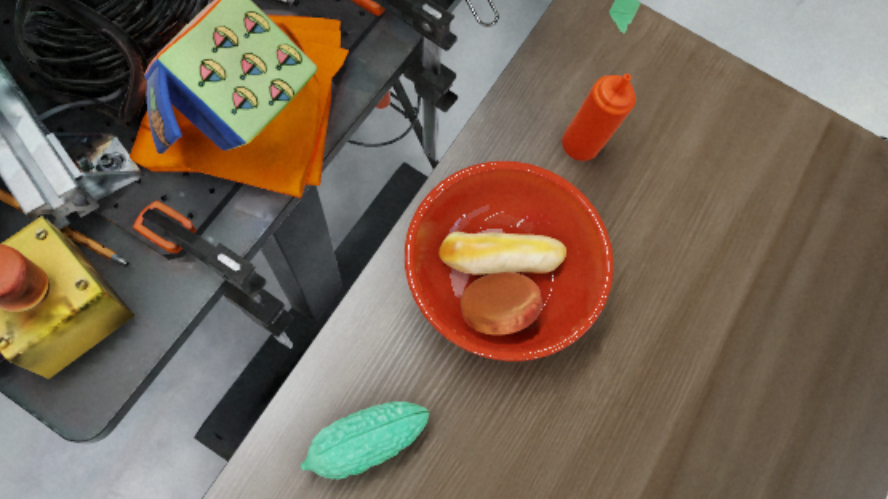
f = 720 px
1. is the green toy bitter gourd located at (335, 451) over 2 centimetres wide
Yes.
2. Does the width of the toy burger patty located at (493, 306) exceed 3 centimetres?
Yes.
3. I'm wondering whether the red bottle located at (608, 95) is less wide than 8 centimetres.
Yes.
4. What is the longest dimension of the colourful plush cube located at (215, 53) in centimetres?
12.2
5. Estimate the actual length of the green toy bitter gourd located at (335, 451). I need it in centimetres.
9.8
